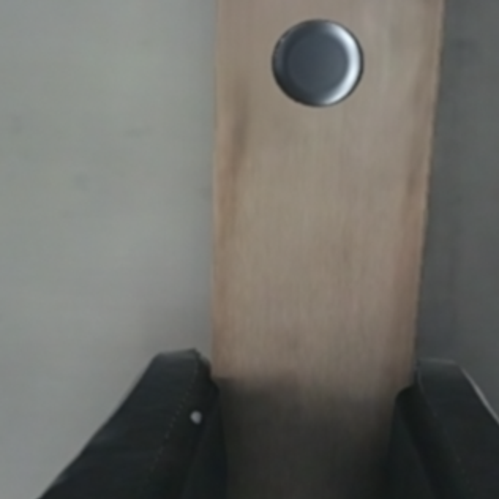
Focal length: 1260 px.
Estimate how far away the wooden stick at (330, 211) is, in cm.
10.0
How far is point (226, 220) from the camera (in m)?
0.10
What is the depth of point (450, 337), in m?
0.14
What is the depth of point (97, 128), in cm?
13.4
